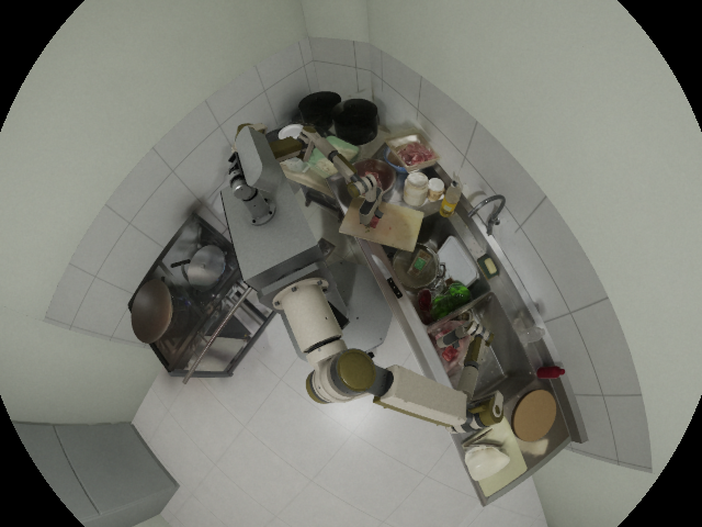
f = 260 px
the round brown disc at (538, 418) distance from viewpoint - 78.6cm
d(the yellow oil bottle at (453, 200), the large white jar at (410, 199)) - 21.6cm
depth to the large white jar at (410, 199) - 120.4cm
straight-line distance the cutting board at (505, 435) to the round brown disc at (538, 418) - 17.5cm
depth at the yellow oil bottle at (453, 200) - 107.3cm
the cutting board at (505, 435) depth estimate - 79.9cm
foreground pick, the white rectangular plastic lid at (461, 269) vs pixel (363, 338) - The white rectangular plastic lid at (461, 269)
